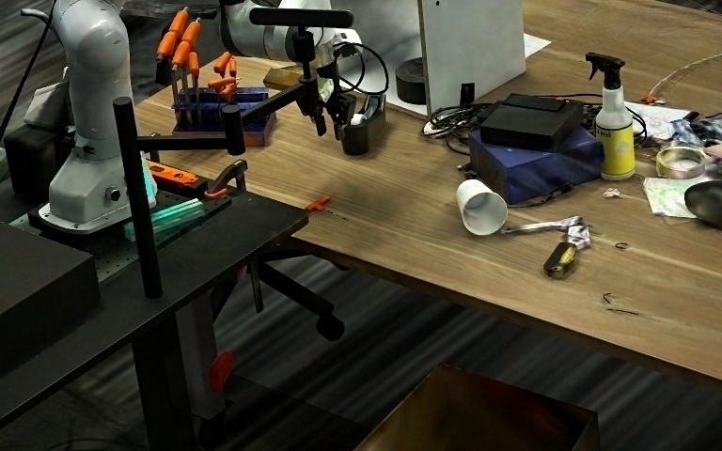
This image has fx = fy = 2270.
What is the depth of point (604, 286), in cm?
402.6
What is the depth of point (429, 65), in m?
4.573
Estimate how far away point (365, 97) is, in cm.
475.3
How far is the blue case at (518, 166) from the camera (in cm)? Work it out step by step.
Actual span ~ 25.6 cm
Edge pixels: (471, 169), (600, 161)
Apparent span = sqrt((600 - 471)**2 + (169 - 161)**2) = 129 px
Depth = focal length * actual span / apparent span = 2270 * 25.6 / 129 = 450.5 cm
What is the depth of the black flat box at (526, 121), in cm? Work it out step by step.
Actual span ~ 19.5 cm
Edge pixels: (477, 118), (578, 126)
Apparent span = sqrt((578 - 477)**2 + (126 - 118)**2) = 101 px
Depth = focal length * actual span / apparent span = 2270 * 19.5 / 101 = 438.3 cm
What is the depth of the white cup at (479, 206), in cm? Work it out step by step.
Actual span ~ 8.5 cm
Edge pixels: (460, 211), (504, 201)
Apparent span = sqrt((504 - 460)**2 + (211 - 201)**2) = 45 px
Depth = focal length * actual span / apparent span = 2270 * 8.5 / 45 = 428.8 cm
